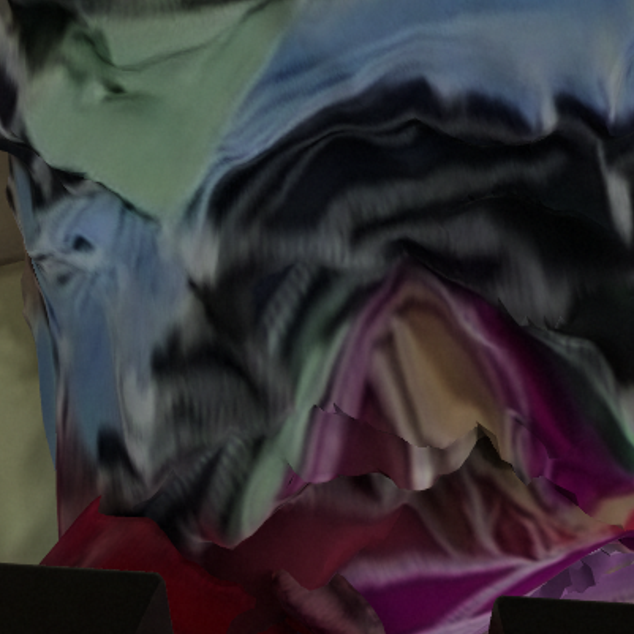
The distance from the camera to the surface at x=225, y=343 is 16.2 cm.
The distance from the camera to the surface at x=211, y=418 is 15.7 cm.
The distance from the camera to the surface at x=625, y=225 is 15.3 cm.
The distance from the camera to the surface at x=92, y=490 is 16.7 cm.
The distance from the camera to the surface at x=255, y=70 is 17.4 cm.
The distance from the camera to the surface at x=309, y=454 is 14.9 cm.
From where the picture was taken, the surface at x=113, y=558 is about 15.0 cm away.
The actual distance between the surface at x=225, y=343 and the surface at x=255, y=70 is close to 6.6 cm.
